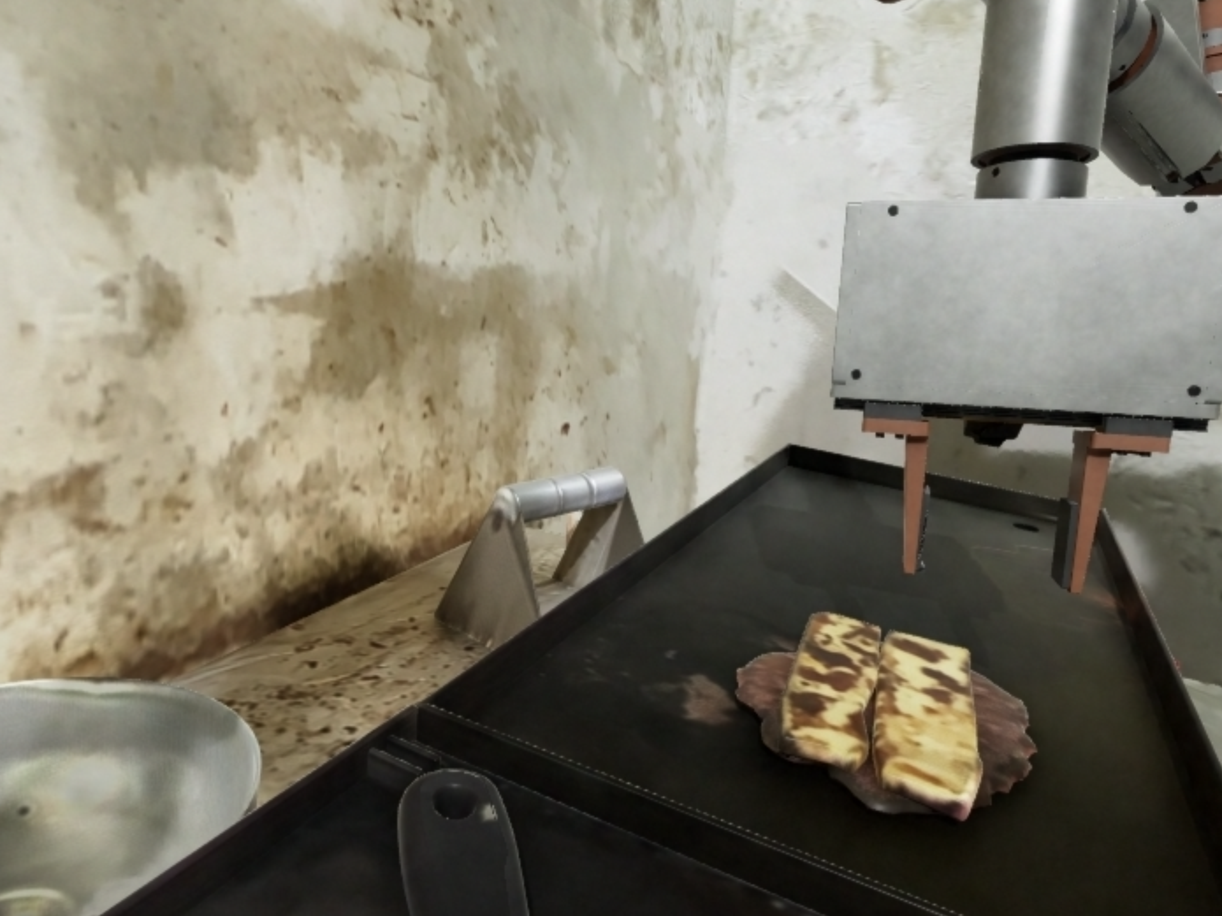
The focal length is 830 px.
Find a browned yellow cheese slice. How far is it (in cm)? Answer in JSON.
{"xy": [915, 755], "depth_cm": 31.8}
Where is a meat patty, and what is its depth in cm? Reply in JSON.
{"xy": [763, 691], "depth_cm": 36.3}
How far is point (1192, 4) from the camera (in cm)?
53.1
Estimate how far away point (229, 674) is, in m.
0.505
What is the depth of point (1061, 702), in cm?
40.9
